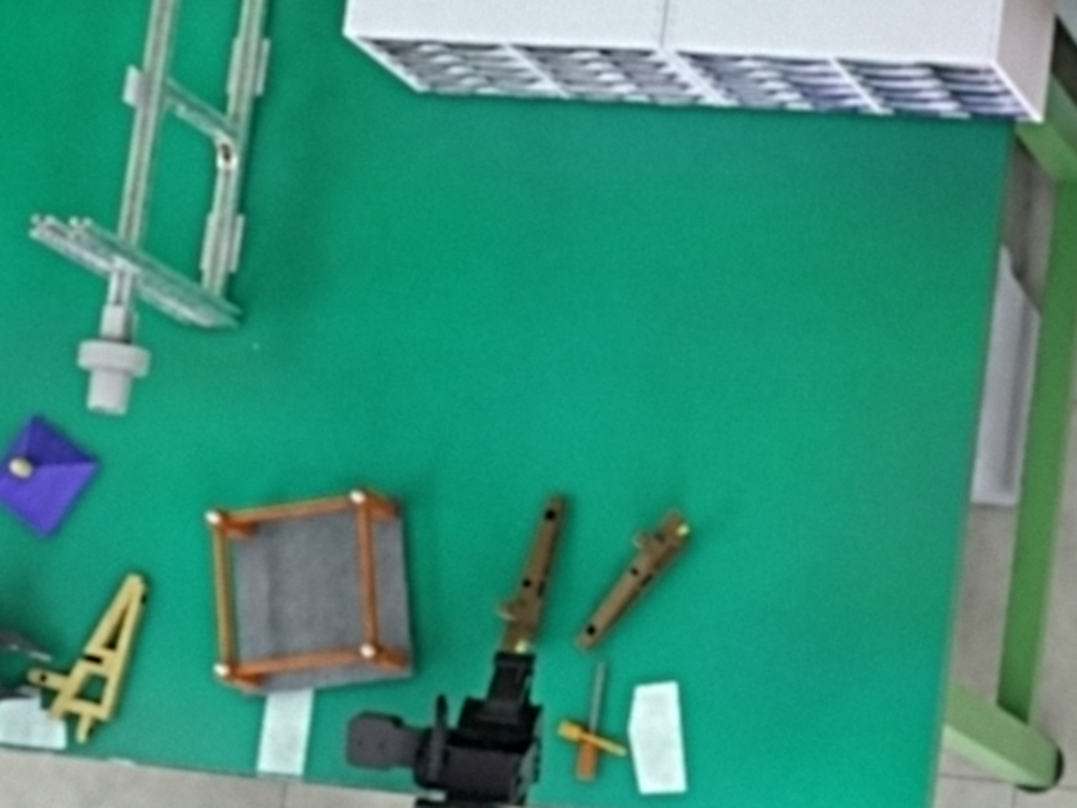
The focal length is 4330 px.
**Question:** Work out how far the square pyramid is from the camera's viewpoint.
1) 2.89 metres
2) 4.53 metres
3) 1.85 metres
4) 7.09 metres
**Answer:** 2) 4.53 metres

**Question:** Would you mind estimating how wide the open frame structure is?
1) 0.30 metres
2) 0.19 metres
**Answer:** 2) 0.19 metres

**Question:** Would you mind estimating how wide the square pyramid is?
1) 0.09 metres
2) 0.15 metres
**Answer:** 1) 0.09 metres

